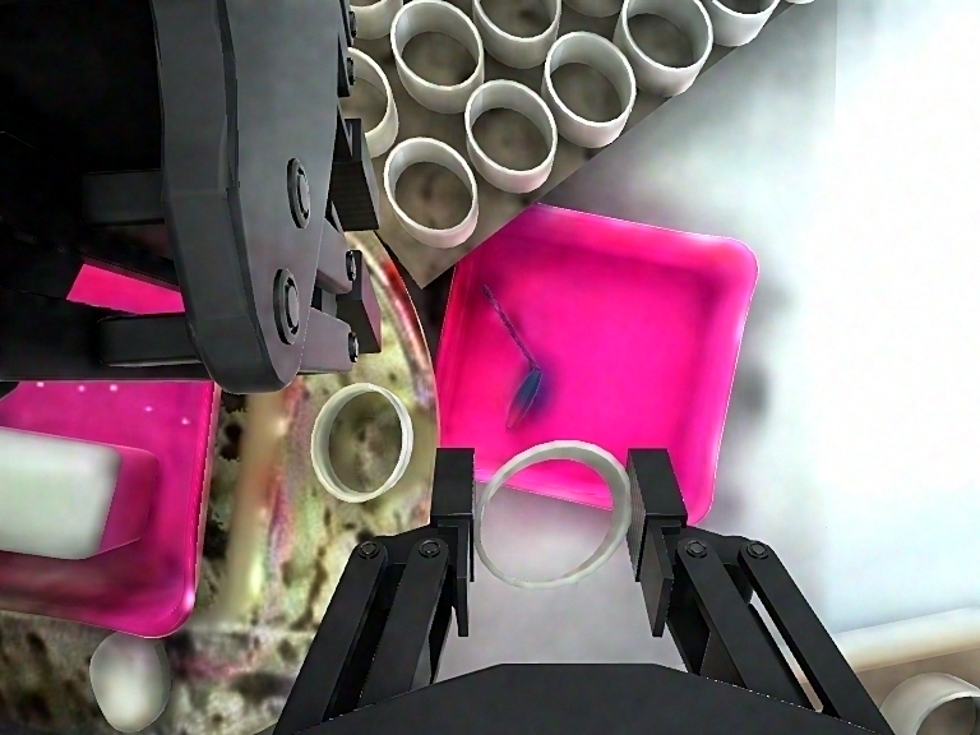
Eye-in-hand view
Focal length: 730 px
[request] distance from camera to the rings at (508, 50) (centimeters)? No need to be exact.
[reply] 25 cm or so.
